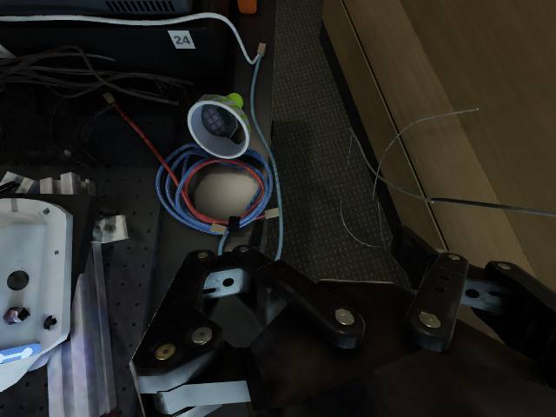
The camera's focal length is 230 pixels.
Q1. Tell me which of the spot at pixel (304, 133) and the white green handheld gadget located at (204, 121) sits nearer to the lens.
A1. The white green handheld gadget located at (204, 121)

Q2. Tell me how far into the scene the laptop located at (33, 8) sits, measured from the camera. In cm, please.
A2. 30.3 cm

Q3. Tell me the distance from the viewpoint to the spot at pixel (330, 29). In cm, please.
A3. 115.9 cm

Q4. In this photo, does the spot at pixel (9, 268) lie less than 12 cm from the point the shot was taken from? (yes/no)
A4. No

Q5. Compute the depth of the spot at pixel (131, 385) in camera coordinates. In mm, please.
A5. 299 mm

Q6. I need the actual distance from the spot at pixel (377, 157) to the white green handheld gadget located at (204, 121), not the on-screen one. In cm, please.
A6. 87.7 cm

